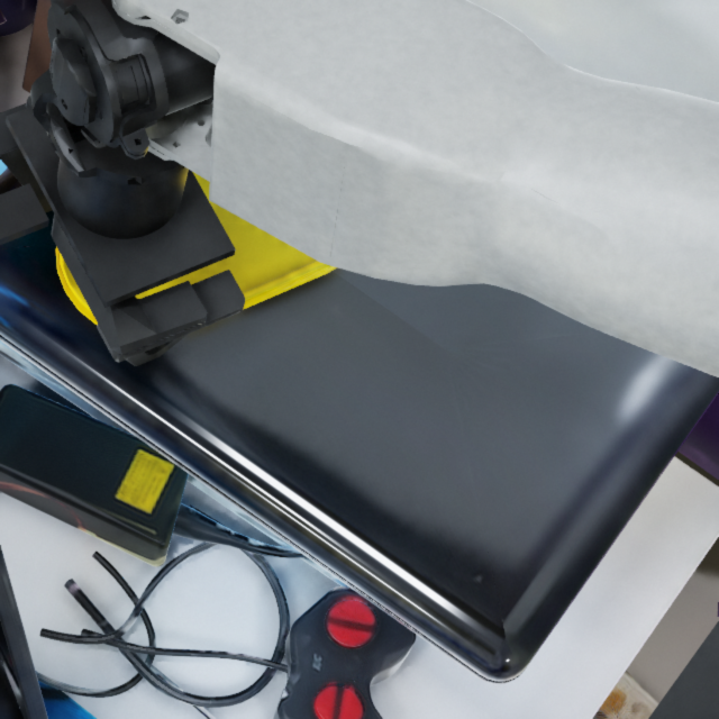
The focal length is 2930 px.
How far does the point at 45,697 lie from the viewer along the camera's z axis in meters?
1.476

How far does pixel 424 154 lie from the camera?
1137 millimetres

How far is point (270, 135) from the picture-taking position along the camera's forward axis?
45.67 inches

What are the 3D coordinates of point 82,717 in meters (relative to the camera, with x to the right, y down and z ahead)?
(-0.140, 0.180, 1.475)

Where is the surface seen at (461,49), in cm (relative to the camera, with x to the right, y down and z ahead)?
(4.0, -12.3, 116.5)

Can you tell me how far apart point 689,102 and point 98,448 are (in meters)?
0.464

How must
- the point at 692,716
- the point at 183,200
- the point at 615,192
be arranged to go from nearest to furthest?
the point at 692,716
the point at 615,192
the point at 183,200

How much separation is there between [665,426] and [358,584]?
173 millimetres

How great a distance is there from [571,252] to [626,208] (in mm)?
29

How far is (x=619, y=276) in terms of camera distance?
1.141 meters

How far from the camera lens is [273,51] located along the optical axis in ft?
3.794

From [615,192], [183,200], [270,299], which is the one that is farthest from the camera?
[270,299]

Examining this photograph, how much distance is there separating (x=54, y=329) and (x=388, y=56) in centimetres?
30.8

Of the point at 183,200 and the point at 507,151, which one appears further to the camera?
the point at 183,200

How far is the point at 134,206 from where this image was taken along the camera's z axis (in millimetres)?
1279

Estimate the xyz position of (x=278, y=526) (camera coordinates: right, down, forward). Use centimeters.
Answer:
(-3.9, 7.9, 138.8)

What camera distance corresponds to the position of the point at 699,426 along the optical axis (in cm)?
189.2

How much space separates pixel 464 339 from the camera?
4.691 feet

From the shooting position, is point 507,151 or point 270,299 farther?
point 270,299

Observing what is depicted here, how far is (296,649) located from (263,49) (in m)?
0.426

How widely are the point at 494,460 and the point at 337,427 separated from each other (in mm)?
77

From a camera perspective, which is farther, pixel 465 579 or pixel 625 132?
pixel 465 579

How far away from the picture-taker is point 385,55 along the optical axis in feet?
3.803
